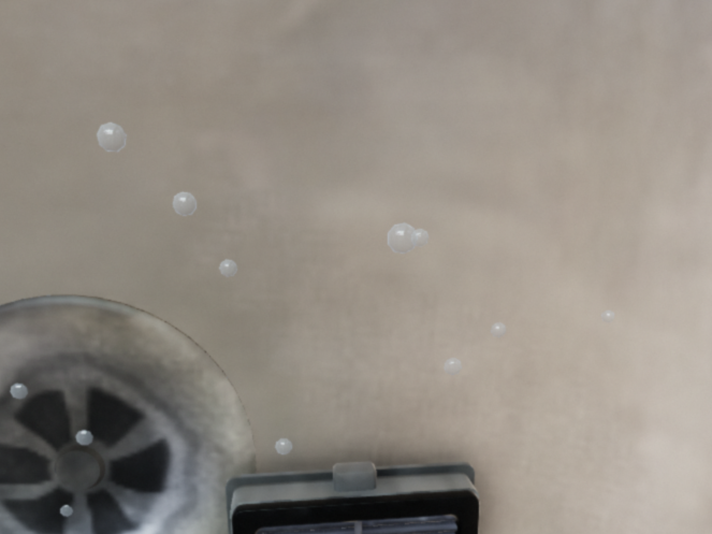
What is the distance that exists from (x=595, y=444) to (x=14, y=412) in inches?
4.46

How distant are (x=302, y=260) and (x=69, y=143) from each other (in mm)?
45

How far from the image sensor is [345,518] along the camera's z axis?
103mm

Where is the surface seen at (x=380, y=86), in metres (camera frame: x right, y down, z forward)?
(0.004, -0.031, 0.110)

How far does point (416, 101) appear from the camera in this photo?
0.111 metres

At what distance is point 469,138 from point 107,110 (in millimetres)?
64

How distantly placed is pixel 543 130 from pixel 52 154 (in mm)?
88

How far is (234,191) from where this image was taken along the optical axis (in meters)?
0.111

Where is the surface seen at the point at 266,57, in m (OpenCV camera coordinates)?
(-0.016, -0.035, 0.109)

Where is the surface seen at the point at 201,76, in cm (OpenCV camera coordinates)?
(-2.7, -3.2, 10.8)

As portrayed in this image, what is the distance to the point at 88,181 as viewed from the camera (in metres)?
0.108

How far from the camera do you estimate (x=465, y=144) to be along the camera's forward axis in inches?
4.41

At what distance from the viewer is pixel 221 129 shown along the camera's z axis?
0.359ft

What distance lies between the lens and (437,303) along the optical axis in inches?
4.54

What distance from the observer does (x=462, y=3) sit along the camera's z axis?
10.9 centimetres

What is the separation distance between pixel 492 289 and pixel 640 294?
0.026 metres

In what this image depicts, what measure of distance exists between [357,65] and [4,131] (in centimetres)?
6.2

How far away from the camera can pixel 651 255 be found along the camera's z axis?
0.354 feet
